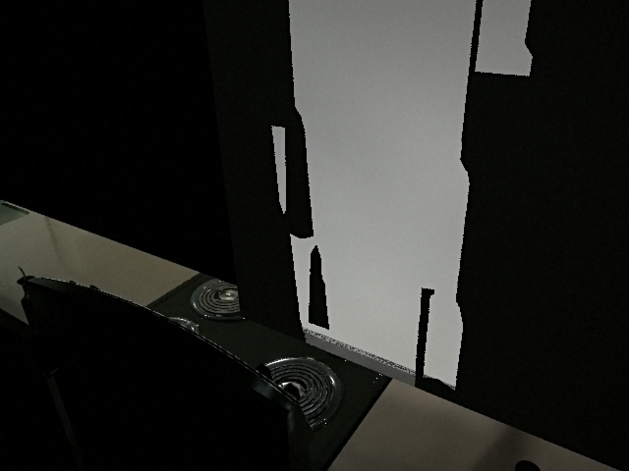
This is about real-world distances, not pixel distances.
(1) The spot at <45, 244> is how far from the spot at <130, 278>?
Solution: 485 millimetres
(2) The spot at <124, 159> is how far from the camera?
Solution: 690 millimetres
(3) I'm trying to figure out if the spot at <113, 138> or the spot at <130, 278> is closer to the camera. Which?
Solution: the spot at <113, 138>
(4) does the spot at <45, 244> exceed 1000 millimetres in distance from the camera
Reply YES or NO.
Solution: YES
